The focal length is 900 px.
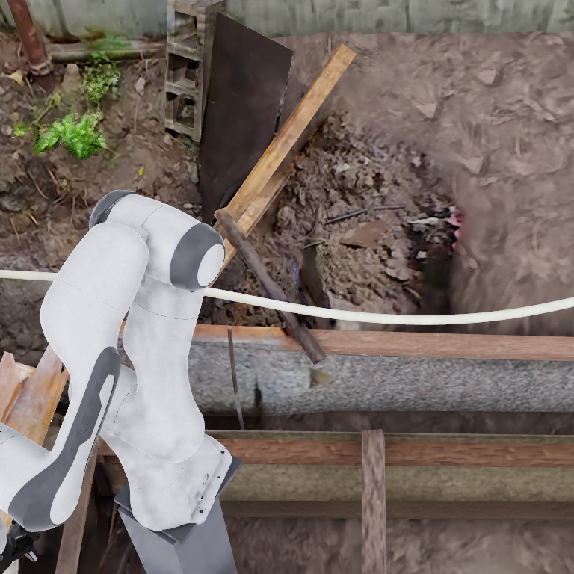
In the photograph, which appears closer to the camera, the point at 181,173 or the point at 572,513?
the point at 572,513

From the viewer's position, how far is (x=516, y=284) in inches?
90.01

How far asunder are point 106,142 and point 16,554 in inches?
59.93

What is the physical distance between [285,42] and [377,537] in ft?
4.49

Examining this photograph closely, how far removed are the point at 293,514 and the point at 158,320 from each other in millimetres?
1172

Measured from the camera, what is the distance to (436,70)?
2443mm

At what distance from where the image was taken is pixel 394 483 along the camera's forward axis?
2345 millimetres

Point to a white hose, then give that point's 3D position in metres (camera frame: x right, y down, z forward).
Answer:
(460, 318), at (0.390, 0.070, 2.023)

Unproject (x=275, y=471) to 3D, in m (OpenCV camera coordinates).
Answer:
(-0.030, 0.477, 2.327)

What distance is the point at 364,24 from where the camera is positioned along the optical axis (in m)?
2.49

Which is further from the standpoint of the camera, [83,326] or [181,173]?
[181,173]

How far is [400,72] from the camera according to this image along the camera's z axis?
2448 millimetres

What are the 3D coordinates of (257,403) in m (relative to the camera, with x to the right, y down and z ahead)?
(-0.078, 0.306, 2.372)

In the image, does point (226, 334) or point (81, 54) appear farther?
point (81, 54)

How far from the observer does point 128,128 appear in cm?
261.9

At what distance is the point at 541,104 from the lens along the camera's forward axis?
2.39m

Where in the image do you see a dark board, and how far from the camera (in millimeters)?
[244, 107], 2390 millimeters

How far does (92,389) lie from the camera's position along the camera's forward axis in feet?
3.93

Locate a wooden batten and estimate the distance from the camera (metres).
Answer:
[225, 220], 2.324 metres

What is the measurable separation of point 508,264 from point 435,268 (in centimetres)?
18.4
